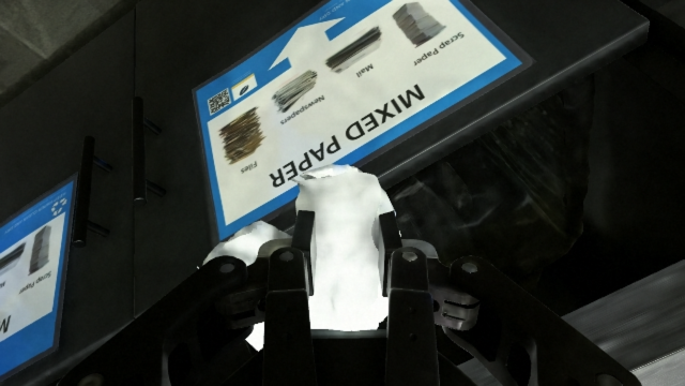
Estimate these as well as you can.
Of the point at (234, 385) and the point at (439, 252), which is a longer way from the camera?

the point at (439, 252)

Depth to the point at (74, 251), please. In cm, please. Say it as you would aloud.

forty-six centimetres

What's the 3D distance the point at (289, 53) to the point at (447, 74), in cm? Say it as you would aloud.

nineteen centimetres

Estimate how far from the lens the point at (447, 74) is. In cm, please. Say it as you would aloud.

thirty-four centimetres

Tell me the distance from the viewpoint to the point at (289, 53). In cm, please. Say it as you would aloud.

forty-five centimetres

